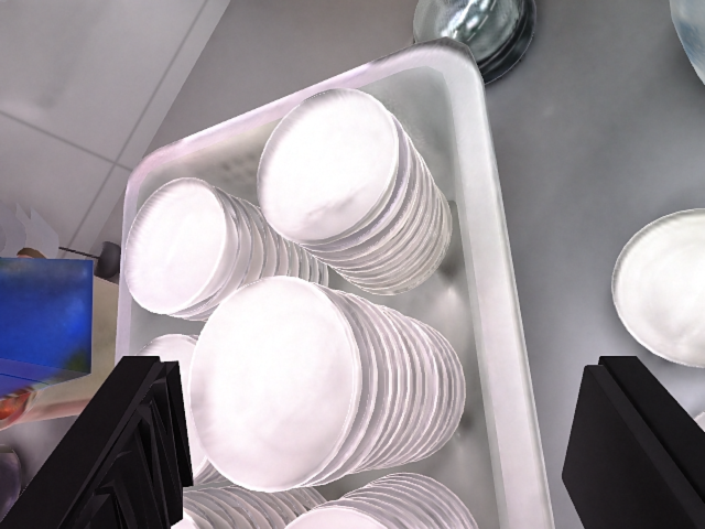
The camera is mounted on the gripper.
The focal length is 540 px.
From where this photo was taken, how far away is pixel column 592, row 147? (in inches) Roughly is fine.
12

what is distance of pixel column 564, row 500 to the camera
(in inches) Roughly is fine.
11

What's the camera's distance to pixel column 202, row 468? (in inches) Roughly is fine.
10

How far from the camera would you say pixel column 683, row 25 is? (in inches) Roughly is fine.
9

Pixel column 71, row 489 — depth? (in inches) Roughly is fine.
3

